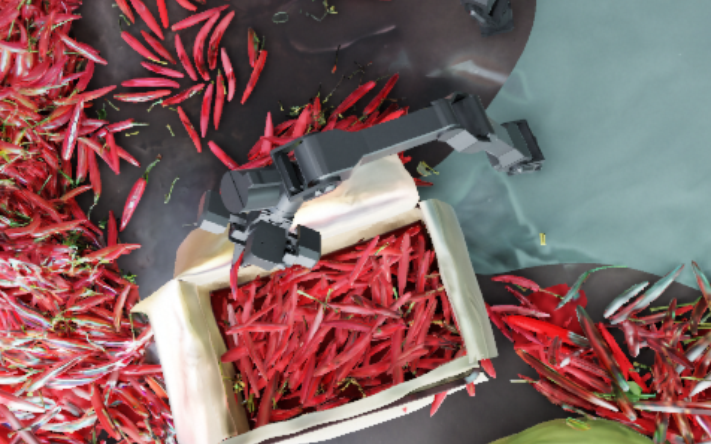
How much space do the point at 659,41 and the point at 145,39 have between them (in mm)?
1029

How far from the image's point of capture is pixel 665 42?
5.485 ft

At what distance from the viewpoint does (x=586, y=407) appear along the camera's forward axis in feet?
5.20

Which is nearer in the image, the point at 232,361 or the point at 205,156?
the point at 232,361

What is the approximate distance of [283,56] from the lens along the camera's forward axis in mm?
1828

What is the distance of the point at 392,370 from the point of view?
5.028 feet

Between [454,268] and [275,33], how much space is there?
66.6 centimetres

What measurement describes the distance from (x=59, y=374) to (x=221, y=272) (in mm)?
395

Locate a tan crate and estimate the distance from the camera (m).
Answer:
[194, 414], 1.523 m

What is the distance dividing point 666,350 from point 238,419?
0.75 metres

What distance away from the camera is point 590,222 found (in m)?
1.65

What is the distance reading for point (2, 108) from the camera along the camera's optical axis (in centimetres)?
174.4

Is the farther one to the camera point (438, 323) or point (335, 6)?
point (335, 6)

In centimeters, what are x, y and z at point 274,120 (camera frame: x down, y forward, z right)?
(-20.2, 181.1, -16.1)

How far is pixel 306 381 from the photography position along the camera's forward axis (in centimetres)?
159.3

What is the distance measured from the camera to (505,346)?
1.65m

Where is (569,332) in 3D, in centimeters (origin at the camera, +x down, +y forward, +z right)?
(19.7, 160.5, 38.3)

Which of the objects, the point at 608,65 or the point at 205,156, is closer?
the point at 608,65
